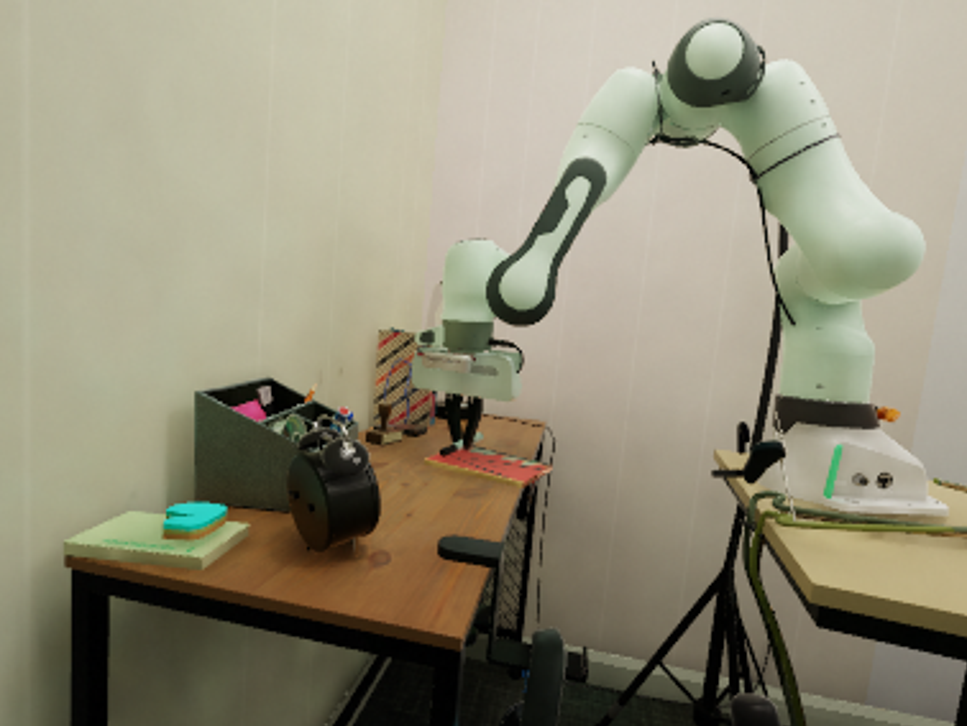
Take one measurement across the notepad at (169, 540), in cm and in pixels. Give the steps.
True size: about 13.2 cm
Opposite edges: (82, 531), (229, 547)
Size in pixels = sqrt((229 - 82)^2 + (547 - 531)^2) = 148 px
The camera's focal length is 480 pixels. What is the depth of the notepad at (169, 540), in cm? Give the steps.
Distance from the camera = focal length * true size / size in pixels = 480 * 13.2 / 148 = 42.8 cm
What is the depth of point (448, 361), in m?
0.758
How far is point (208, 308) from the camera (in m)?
0.603
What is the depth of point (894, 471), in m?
0.658
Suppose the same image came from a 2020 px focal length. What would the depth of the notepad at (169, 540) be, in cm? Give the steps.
Distance from the camera = focal length * true size / size in pixels = 2020 * 13.2 / 148 = 180.2 cm
